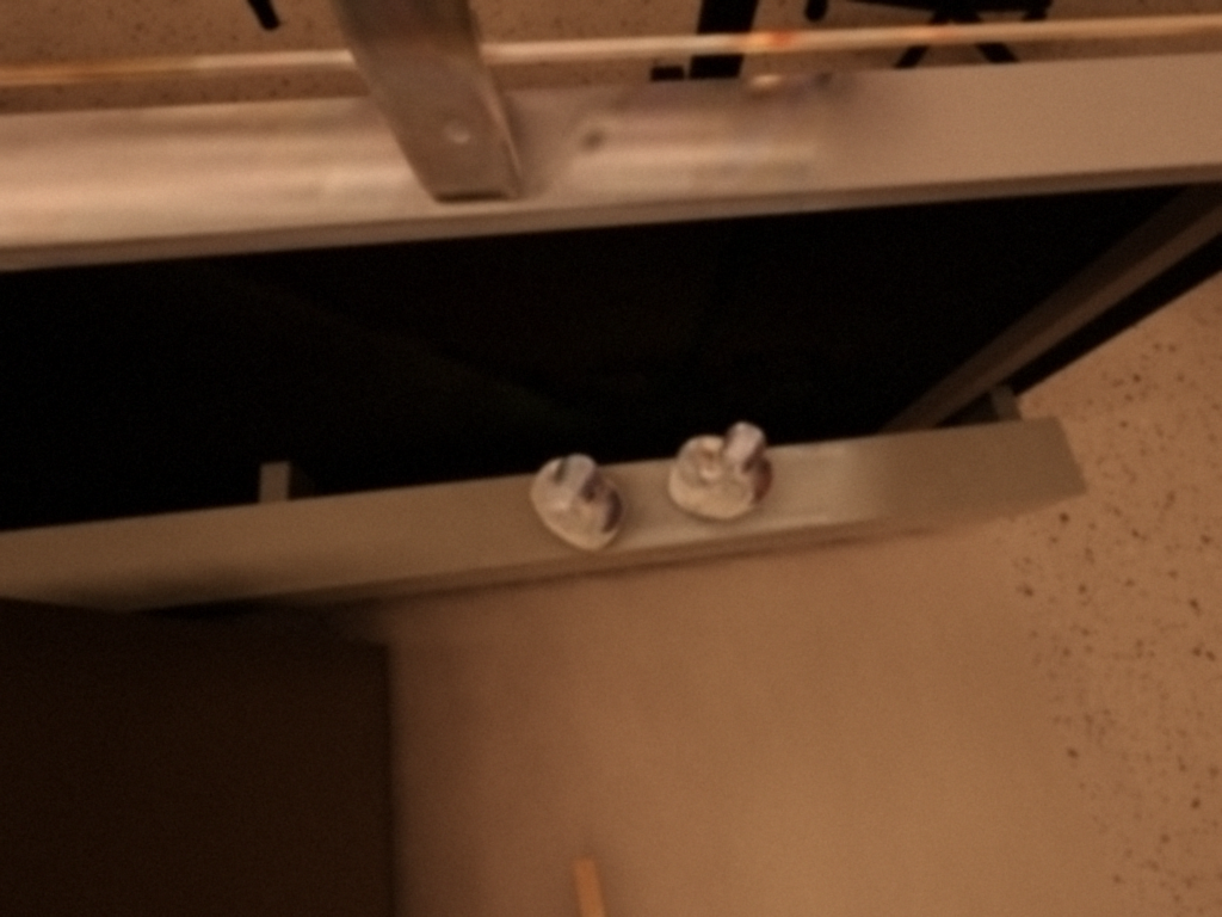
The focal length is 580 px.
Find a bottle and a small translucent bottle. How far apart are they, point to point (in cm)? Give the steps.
Bottle: pixel (696, 473), depth ≈ 53.5 cm
Small translucent bottle: pixel (588, 497), depth ≈ 50.0 cm
Gap across the image ≈ 9.9 cm
Depth gap = 53.5 − 50.0 = 3.5 cm
Straight-line distance = √(gap across the image² + depth gap²) = √(9.9² + 3.5²) = 10.5 cm
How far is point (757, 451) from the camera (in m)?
0.49
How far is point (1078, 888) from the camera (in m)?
0.91
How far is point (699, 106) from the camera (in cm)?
31.4
